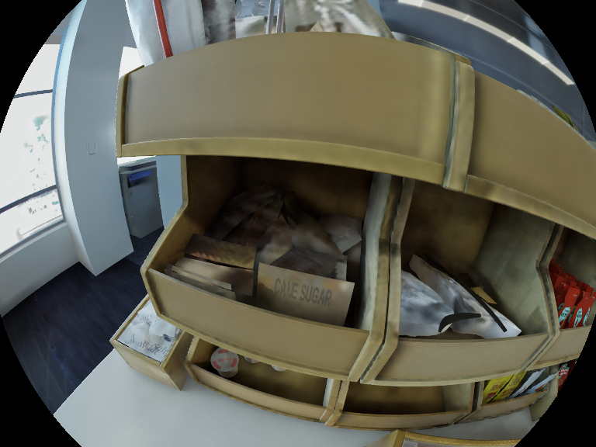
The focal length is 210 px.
camera-nearest of the wooden bin organizer at (209, 110) and the brown packet at (242, 253): The wooden bin organizer.
camera-nearest of the wooden box at (165, 374) and the surface at (430, 348): The surface at (430, 348).
camera-nearest of the surface at (342, 230) and the surface at (376, 79): The surface at (376, 79).
camera-nearest of the surface at (462, 226) and the surface at (354, 295): The surface at (354, 295).
range to the surface at (398, 19): 14.7 centimetres.
